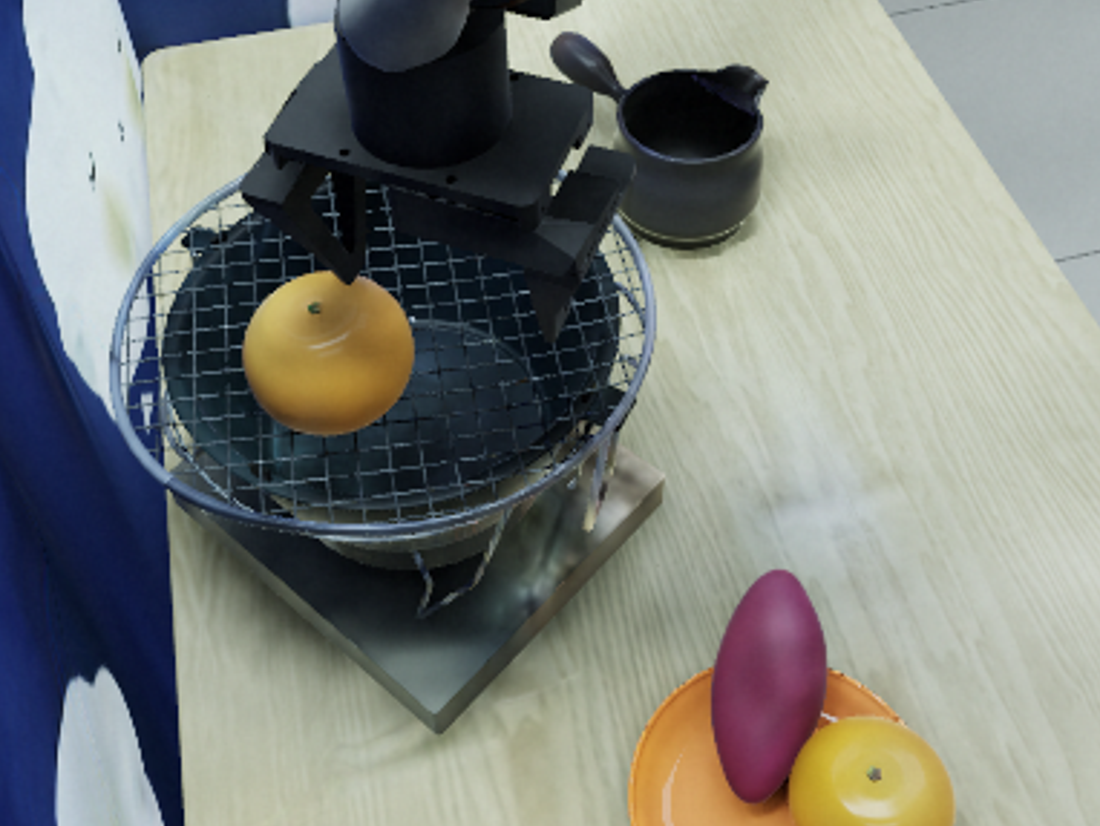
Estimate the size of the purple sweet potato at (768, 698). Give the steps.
Actual span ~ 10.8 cm
Opposite edges: (768, 572), (768, 800)
Apparent span = 800 - 572 = 228 px
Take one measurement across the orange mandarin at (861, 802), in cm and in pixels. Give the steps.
Actual span ~ 7.5 cm
Opposite edges: (789, 802), (955, 802)
Apparent span = 955 - 789 = 166 px
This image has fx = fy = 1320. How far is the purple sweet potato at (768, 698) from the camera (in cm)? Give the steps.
Depth = focal length * actual span / apparent span = 1320 * 10.8 / 228 = 62.5 cm
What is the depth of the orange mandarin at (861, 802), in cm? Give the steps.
Depth = focal length * actual span / apparent span = 1320 * 7.5 / 166 = 59.6 cm
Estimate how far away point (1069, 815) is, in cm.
65.4
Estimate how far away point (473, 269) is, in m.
0.757
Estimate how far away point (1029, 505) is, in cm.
77.2
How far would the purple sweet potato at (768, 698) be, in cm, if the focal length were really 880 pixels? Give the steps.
Depth = focal length * actual span / apparent span = 880 * 10.8 / 228 = 41.7 cm
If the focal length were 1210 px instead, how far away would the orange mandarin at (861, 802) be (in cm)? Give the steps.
Depth = focal length * actual span / apparent span = 1210 * 7.5 / 166 = 54.7 cm
